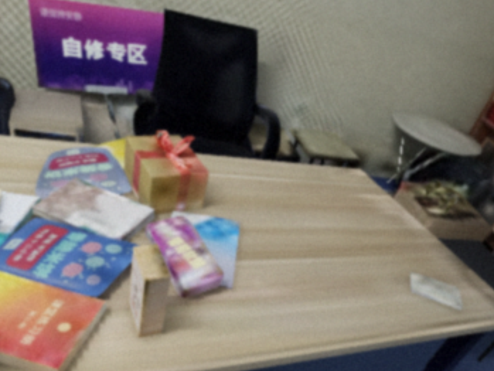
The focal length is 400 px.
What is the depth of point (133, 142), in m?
1.090
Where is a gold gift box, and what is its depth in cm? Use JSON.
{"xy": [164, 187], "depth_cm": 103.2}
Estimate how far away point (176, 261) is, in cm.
89.3
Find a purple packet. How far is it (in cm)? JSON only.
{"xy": [180, 261], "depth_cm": 89.6}
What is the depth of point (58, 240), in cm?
86.3
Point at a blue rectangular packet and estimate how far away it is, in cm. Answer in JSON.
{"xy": [78, 266], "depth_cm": 81.9}
